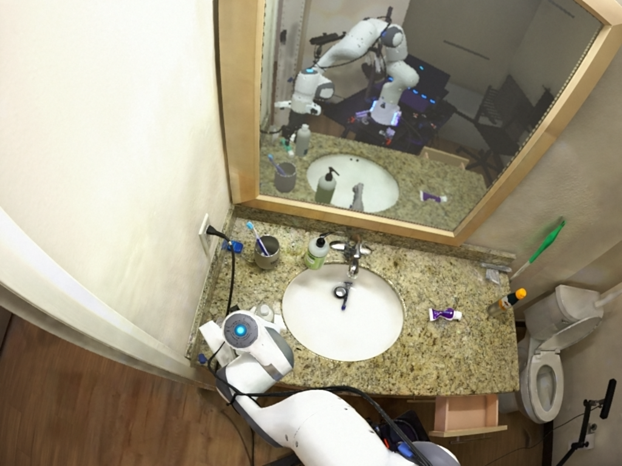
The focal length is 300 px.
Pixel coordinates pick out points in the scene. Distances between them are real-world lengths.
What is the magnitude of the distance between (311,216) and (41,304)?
0.88 m

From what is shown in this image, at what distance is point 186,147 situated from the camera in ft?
1.85

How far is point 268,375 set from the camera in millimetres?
556

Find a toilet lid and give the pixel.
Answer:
(572, 337)

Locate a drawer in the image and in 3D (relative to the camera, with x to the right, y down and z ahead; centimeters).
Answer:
(452, 415), at (54.2, 70.0, 92.5)

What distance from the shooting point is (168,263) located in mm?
582

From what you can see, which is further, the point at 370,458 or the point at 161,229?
the point at 161,229

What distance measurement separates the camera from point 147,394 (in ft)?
4.52

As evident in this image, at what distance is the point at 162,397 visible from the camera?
1389 millimetres

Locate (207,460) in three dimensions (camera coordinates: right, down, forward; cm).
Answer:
(-56.0, 123.0, 124.4)

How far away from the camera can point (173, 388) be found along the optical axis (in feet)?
4.69

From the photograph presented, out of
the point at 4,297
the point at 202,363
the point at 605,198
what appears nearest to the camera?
the point at 4,297

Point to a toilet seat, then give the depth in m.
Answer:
[537, 361], 1.325 m

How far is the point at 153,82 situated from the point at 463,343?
3.811 ft

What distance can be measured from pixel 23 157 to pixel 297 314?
97.7 centimetres

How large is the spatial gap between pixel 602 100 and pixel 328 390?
3.093ft

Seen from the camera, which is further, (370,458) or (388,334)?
(388,334)

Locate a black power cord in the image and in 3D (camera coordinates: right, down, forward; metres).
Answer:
(211, 230), at (-0.273, -0.007, 0.795)

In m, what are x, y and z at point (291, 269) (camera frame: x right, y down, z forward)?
(-0.067, 0.123, 1.025)

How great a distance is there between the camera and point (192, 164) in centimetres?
62.3

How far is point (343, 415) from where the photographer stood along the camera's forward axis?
0.35m
